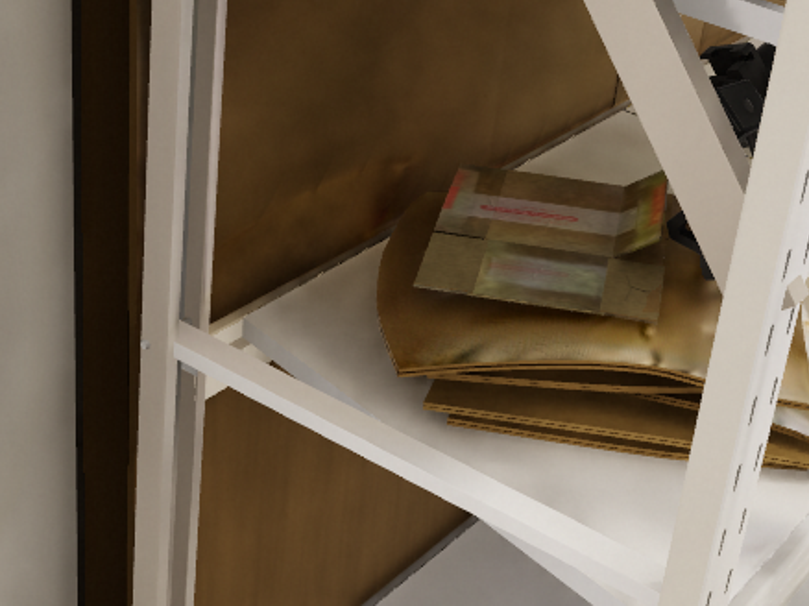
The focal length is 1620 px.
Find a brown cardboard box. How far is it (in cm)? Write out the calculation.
Position in the image: (479, 241)
Edges: (439, 213), (664, 248)
Span in the image = sqrt((664 - 439)^2 + (248 - 213)^2) = 228 px
Physical span: about 19.0 cm
Distance = focal length * physical span / span in the image = 1620 * 19.0 / 228 = 135.0 cm
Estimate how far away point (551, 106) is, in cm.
174.3
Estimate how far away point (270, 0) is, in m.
1.279
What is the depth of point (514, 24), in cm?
161.5
